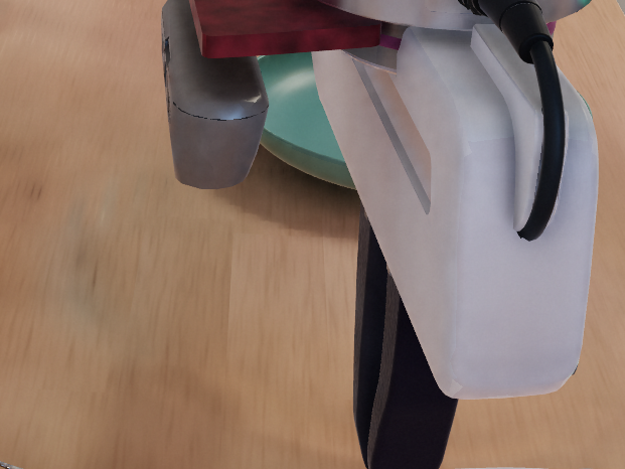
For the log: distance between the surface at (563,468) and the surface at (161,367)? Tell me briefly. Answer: roughly 165 millimeters
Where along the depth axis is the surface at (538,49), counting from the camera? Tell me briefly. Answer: Roughly 360 millimeters from the viewpoint.
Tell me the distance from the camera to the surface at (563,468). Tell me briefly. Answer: The camera is 610 millimeters from the surface at (563,468).
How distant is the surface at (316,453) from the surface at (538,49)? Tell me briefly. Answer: Just about 281 millimeters.
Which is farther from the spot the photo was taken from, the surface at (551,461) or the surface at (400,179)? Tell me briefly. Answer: It would be the surface at (551,461).
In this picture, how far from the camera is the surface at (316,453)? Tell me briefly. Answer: 608 millimeters or so.
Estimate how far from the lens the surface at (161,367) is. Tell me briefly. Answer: I'd estimate 653 millimeters.
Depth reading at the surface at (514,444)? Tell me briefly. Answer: Estimated at 622 millimeters.
